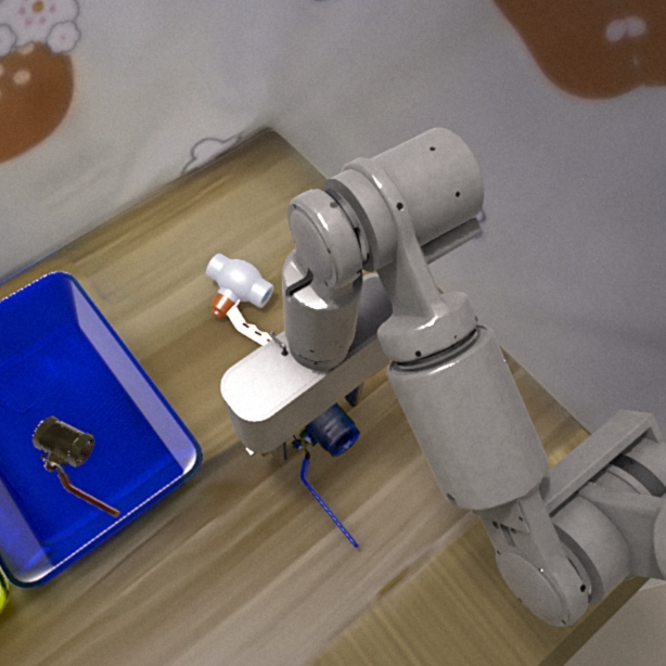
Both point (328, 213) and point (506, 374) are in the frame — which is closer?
point (328, 213)

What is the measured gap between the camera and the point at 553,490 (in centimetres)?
45.4

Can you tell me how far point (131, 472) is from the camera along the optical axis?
0.668 meters

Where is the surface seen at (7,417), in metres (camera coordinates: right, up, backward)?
(-0.329, -0.085, -0.688)

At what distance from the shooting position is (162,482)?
0.665 m

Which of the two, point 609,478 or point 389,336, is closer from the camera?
point 389,336

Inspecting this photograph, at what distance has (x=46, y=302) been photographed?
0.691 m

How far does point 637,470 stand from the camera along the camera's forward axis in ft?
1.547

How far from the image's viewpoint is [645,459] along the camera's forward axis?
0.480 meters

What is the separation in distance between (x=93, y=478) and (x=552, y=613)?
1.431 ft

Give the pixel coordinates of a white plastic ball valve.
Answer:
(232, 278)

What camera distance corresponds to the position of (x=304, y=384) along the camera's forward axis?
50.0cm

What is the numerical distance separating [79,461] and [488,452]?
429 mm

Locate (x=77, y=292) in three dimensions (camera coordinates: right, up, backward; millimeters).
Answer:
(-254, 40, -676)

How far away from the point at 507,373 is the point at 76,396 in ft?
1.545

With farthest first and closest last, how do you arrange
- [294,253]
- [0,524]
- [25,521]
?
[25,521] > [0,524] > [294,253]

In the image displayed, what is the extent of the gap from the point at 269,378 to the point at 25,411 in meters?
0.329

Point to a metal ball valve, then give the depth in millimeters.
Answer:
(321,432), 662 millimeters

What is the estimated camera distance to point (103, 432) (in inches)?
26.97
